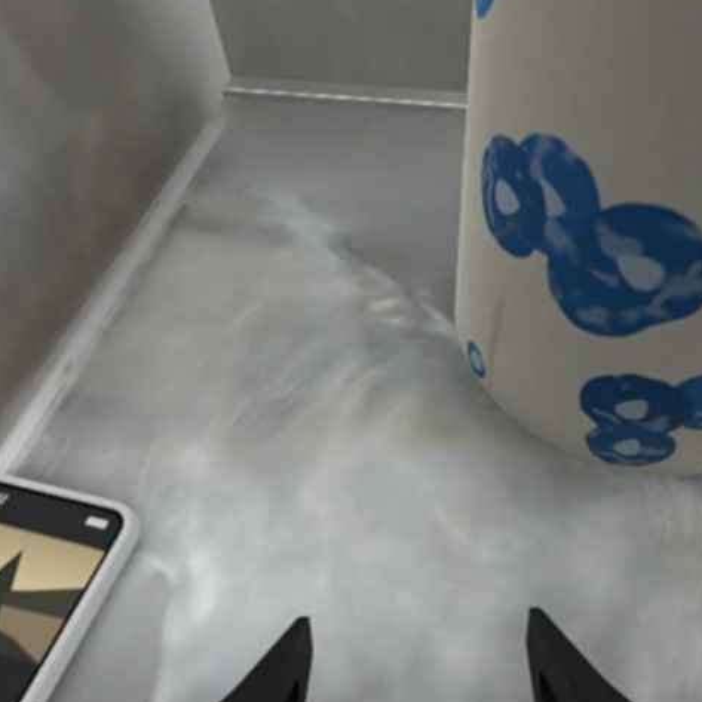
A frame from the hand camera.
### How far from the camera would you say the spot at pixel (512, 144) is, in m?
around 0.150 metres

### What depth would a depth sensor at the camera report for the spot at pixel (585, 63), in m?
around 0.114 metres

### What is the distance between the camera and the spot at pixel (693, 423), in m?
around 0.166 metres

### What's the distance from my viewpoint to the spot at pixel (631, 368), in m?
around 0.158 metres

